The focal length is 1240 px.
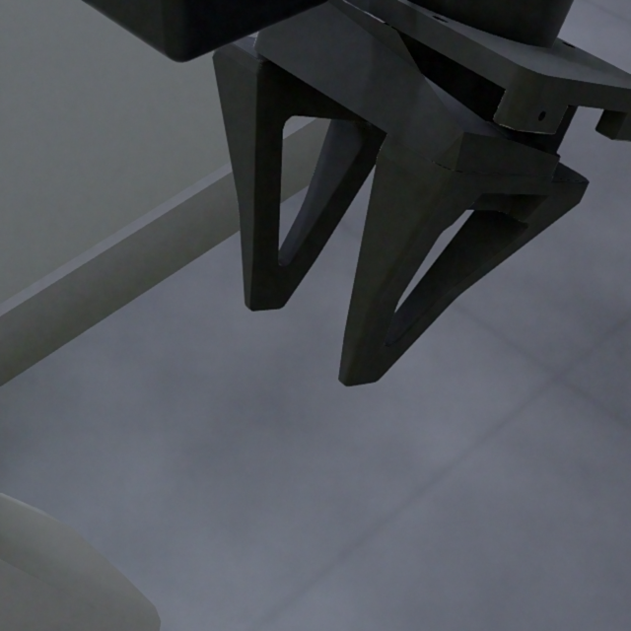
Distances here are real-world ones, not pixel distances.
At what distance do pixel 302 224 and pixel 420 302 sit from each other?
0.047 metres

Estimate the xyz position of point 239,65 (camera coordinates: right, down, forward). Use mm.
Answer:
(-19, -63, 314)

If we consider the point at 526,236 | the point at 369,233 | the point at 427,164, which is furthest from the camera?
the point at 526,236

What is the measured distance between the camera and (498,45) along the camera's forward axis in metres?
0.275

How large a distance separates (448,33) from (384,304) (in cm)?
7.2

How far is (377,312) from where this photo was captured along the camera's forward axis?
313mm

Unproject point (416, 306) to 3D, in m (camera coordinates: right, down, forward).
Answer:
(0.027, -0.003, 0.332)

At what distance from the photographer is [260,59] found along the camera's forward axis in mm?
310

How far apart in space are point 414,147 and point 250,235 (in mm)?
74

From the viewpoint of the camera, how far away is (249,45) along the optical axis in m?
0.320

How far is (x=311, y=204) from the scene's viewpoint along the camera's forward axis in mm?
357

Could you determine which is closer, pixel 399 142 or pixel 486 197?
pixel 399 142

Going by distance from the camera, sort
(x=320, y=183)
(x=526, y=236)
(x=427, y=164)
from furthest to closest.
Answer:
(x=320, y=183) → (x=526, y=236) → (x=427, y=164)

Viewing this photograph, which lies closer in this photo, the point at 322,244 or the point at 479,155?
the point at 479,155

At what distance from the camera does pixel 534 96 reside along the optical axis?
264 mm

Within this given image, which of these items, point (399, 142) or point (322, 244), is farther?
point (322, 244)

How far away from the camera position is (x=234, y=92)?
320 millimetres

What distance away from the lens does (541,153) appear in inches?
11.71

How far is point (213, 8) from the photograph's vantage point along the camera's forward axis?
229 millimetres

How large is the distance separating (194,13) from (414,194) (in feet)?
0.250

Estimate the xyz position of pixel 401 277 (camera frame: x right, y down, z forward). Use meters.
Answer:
(0.021, -0.009, 0.304)

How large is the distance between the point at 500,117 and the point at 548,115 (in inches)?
0.51

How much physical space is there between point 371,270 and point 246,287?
0.187ft
